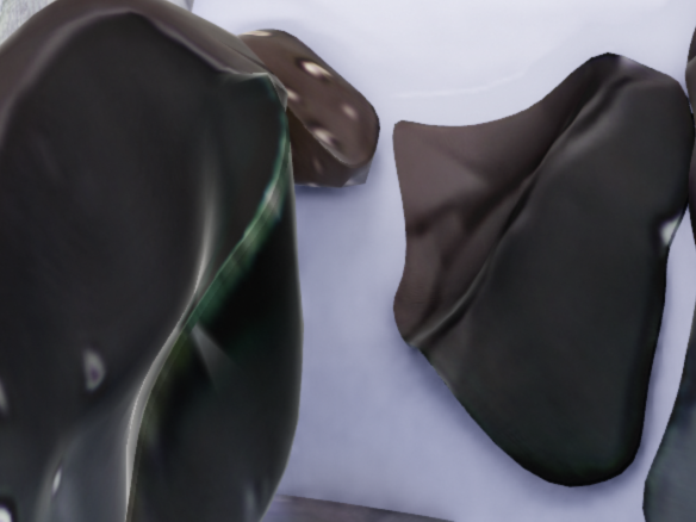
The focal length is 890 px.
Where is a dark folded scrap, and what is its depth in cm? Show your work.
Position in the image: (570, 358)
Endpoints: (405, 250), (665, 278)
Apparent span = √((665 - 405)² + (278 - 250)²) = 262 px
True span ≈ 8.9 cm
Distance from the camera = focal length × true span / apparent span = 890 × 8.9 / 262 = 30.2 cm
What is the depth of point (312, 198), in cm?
34.6
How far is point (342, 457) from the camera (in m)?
0.311
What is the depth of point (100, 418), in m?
0.220
